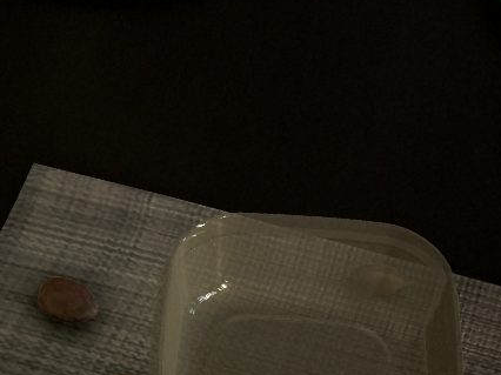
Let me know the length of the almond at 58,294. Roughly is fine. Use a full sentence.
The longest side of the almond at 58,294 is approximately 0.02 meters.

